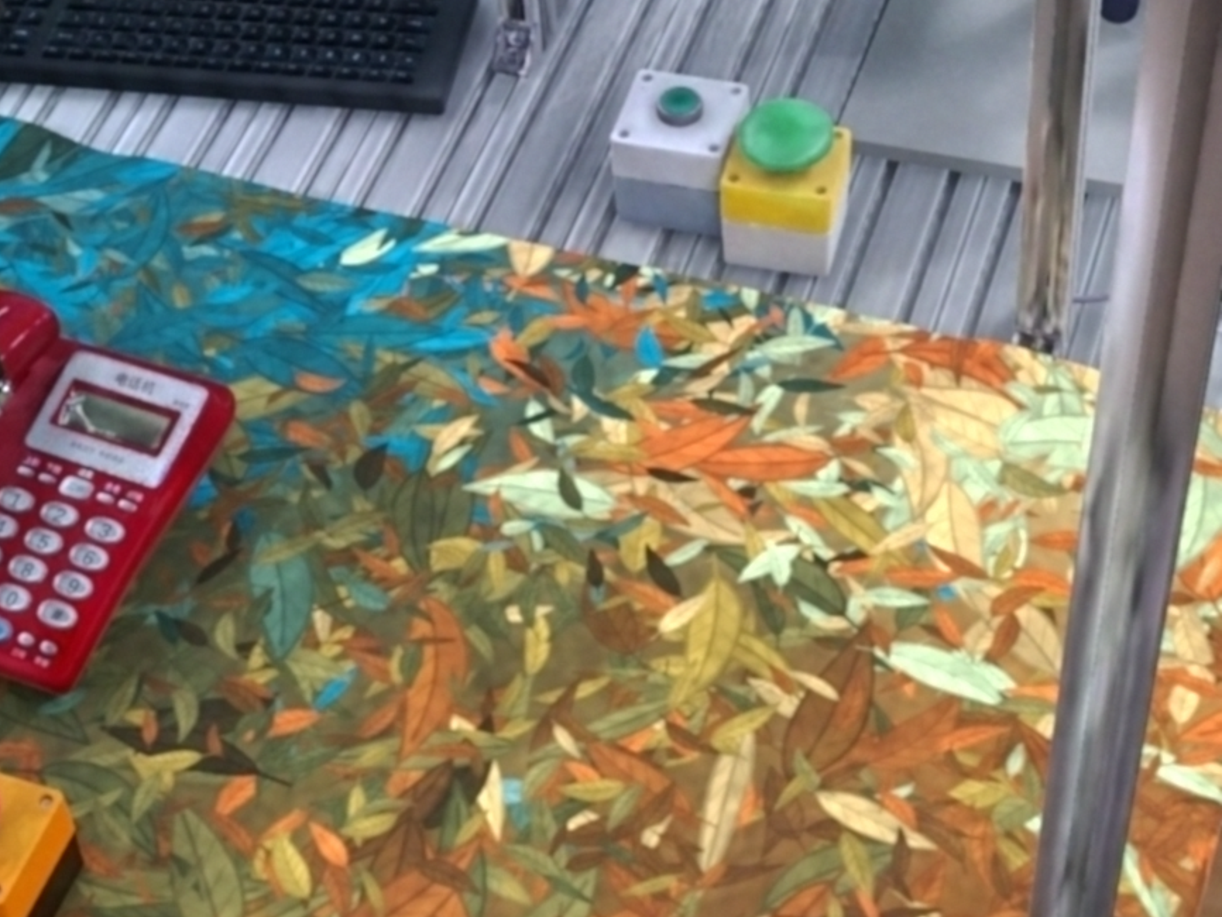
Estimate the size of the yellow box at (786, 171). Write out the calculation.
Physical span ≈ 10.7 cm
Opposite edges: (773, 269), (797, 100)
Span in the image = √((797 - 773)² + (269 - 100)²) = 171 px
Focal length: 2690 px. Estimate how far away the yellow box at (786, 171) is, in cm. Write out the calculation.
Depth = focal length × physical span / span in the image = 2690 × 10.7 / 171 = 168.3 cm
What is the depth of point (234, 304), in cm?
168.3
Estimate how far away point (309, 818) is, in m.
1.428
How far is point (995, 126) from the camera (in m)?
1.712
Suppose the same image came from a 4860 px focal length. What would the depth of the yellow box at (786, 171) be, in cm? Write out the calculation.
Depth = focal length × physical span / span in the image = 4860 × 10.7 / 171 = 304.1 cm
